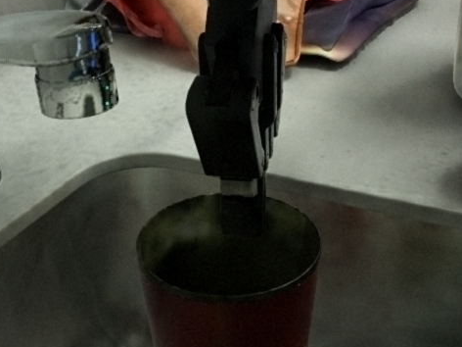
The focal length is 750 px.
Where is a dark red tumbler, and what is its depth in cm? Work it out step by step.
Location: (205, 334)
Endpoints: (149, 324), (311, 324)
Size in the image = 311 - 149 = 162 px
Real size ≈ 7.7 cm
Distance = focal length × real size / size in the image = 750 × 7.7 / 162 = 35.6 cm
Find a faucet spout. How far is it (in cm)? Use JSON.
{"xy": [81, 61], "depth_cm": 20.1}
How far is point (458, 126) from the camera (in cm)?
48.1
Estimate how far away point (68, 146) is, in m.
0.484
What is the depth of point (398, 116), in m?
0.500
